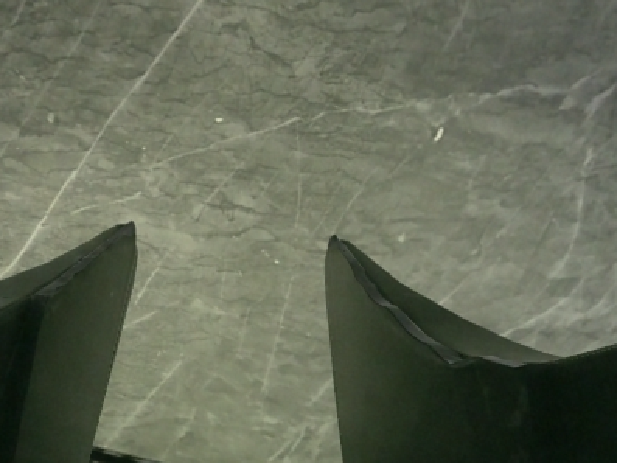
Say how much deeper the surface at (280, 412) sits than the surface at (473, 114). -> 6.0 cm
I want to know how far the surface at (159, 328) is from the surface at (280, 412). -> 10.5 cm
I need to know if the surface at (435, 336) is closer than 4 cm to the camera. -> no
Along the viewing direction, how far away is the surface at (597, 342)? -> 38.6 cm
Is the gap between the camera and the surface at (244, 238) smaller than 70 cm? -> yes
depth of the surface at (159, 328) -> 35.7 cm
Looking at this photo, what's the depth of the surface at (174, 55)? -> 29.9 cm
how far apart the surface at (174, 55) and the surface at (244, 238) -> 11.8 cm
